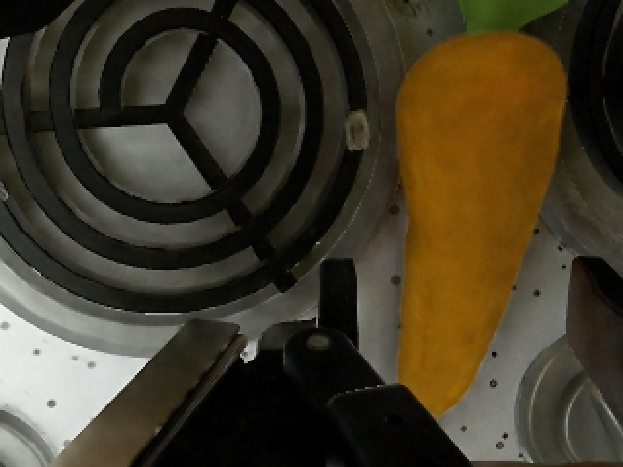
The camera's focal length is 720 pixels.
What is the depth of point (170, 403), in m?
0.099
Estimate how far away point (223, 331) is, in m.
0.119
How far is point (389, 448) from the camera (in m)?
0.088
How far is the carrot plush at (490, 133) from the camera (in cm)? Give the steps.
True size ~ 4.2 cm
Edges: (396, 123), (560, 142)
Apparent size = sqrt((560 - 396)**2 + (142 - 123)**2) = 165 px
Depth = focal length * true size / apparent size = 720 * 4.2 / 165 = 18.3 cm
